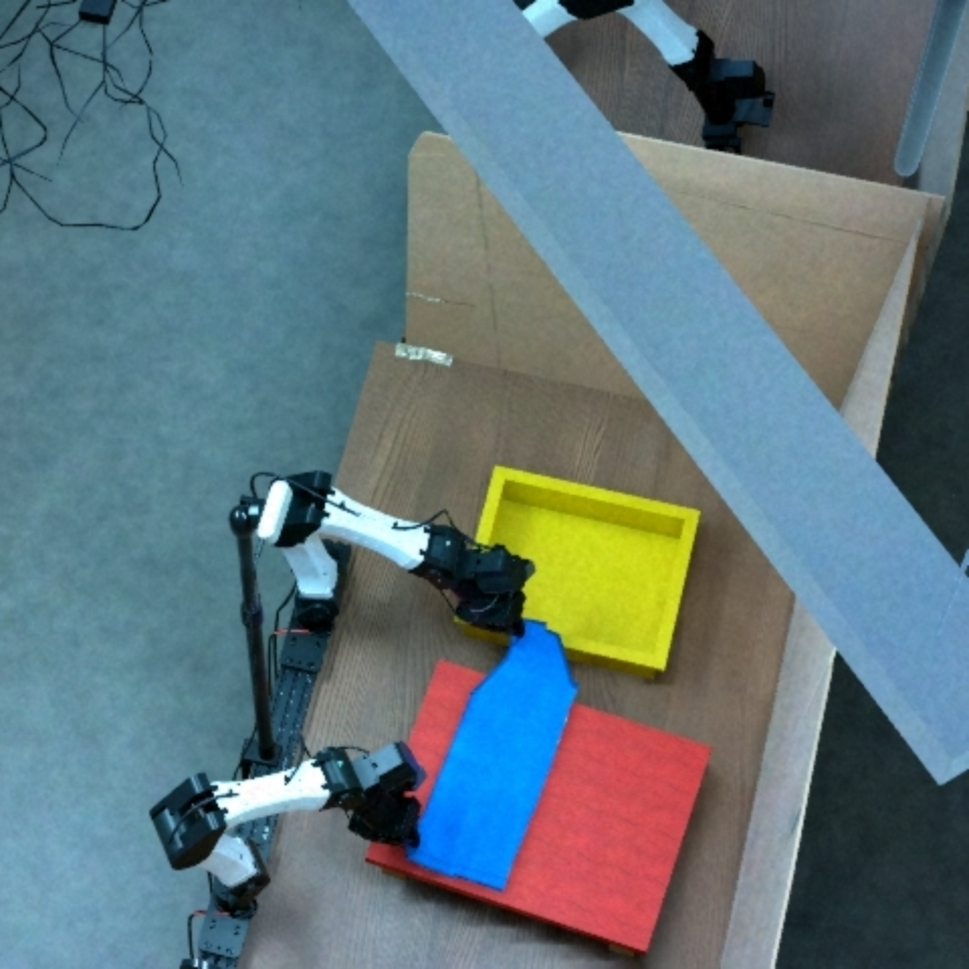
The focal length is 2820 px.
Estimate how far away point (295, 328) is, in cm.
583.4
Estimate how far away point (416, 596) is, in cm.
473.4
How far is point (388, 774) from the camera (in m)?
4.228
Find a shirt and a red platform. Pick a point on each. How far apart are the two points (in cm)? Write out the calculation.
Shirt: at (479, 784), depth ≈ 445.3 cm
Red platform: at (584, 875), depth ≈ 439.0 cm
Difference in the image plane ≈ 20.9 cm
Depth difference = 445.3 - 439.0 = 6.3 cm
Distance = √(difference in the image plane² + depth difference²) = √(20.9² + 6.3²) = 21.8 cm
